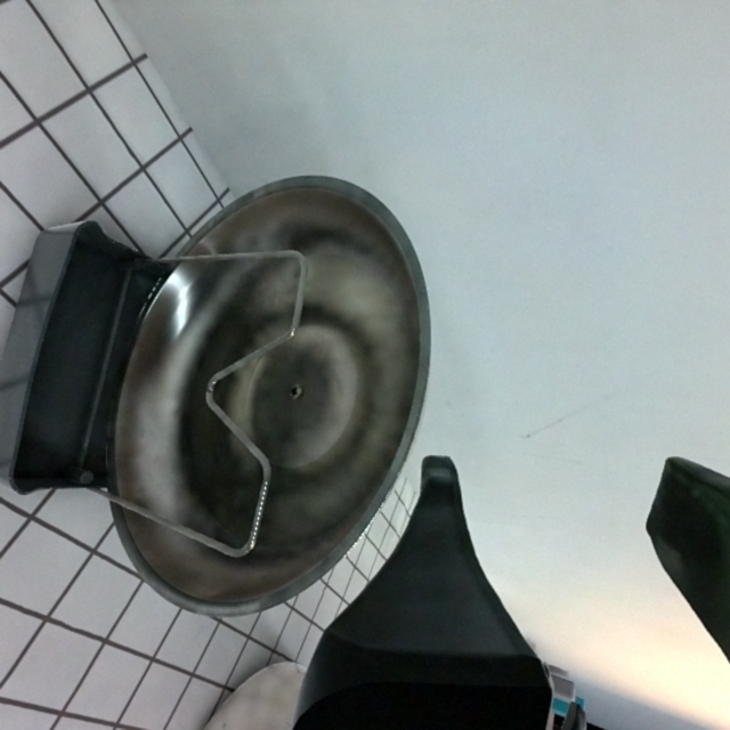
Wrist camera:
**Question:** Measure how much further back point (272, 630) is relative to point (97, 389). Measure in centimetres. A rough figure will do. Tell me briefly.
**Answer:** Close to 17 cm.

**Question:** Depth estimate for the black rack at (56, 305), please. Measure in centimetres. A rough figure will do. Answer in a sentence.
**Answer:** It's roughly 26 cm from the lens.

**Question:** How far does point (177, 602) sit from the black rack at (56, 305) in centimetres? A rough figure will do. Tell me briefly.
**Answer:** Just about 17 cm.

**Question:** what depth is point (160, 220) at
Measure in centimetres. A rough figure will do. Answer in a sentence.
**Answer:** Point (160, 220) sits about 32 cm away.

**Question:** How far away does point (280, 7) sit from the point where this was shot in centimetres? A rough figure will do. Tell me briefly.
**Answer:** Looks like 25 cm.

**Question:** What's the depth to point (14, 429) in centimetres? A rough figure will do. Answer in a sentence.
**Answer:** That's 22 cm.

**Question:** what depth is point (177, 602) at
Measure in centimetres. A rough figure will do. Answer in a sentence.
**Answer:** I'd say 21 cm.

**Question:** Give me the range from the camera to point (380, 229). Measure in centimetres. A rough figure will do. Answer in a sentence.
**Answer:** It's about 23 cm away.

